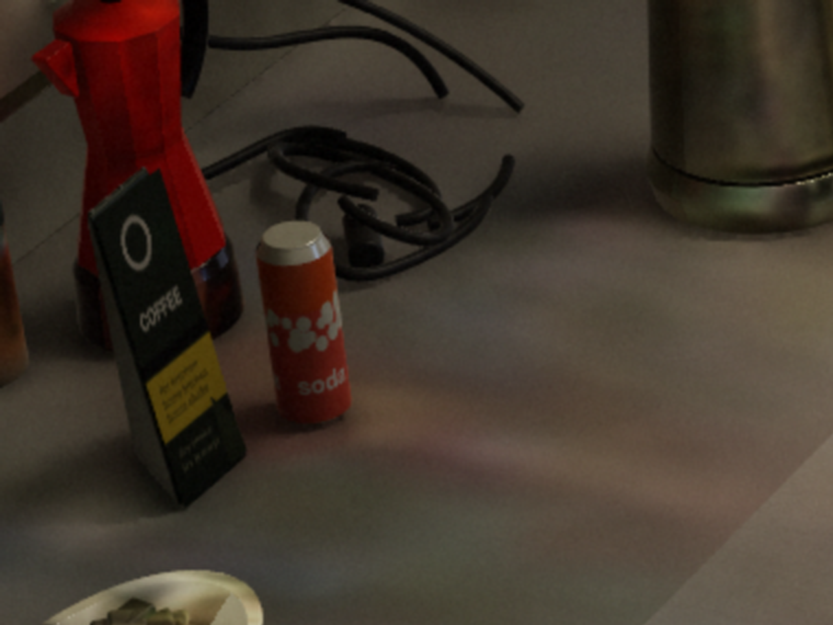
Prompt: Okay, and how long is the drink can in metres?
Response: About 0.13 m

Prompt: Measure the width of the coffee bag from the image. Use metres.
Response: About 0.06 m

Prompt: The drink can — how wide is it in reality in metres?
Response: About 0.05 m

